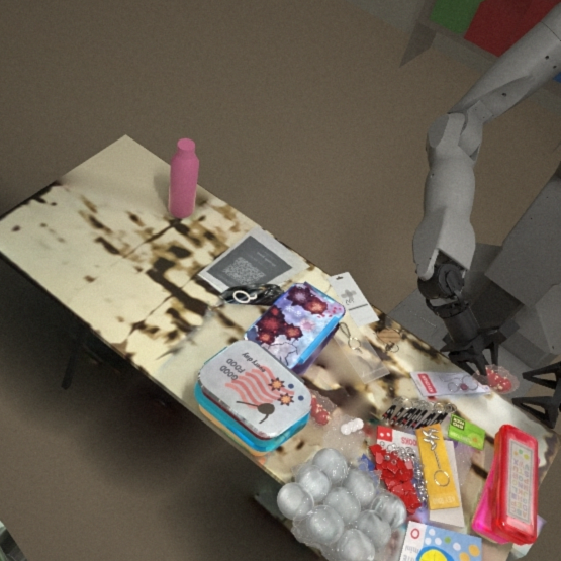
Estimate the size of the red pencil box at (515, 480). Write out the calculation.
True size ~ 20.9 cm
Edge pixels: (513, 542), (517, 427)
Apparent size = sqrt((517 - 513)**2 + (542 - 427)**2) = 115 px
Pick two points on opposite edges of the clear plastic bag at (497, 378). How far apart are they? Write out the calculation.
True size ~ 5.9 cm
Edge pixels: (487, 392), (505, 369)
Apparent size = sqrt((505 - 487)**2 + (392 - 369)**2) = 29 px
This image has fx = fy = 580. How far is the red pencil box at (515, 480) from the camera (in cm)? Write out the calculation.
Depth = focal length * true size / apparent size = 580 * 20.9 / 115 = 105.4 cm
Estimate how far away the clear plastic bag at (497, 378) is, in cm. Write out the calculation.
Depth = focal length * true size / apparent size = 580 * 5.9 / 29 = 118.0 cm
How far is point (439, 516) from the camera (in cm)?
108.2
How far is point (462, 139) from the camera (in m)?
1.317
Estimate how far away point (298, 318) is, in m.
1.204
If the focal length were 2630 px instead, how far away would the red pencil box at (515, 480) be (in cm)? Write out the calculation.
Depth = focal length * true size / apparent size = 2630 * 20.9 / 115 = 478.0 cm
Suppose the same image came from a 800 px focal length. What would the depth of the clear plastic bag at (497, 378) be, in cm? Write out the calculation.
Depth = focal length * true size / apparent size = 800 * 5.9 / 29 = 162.8 cm
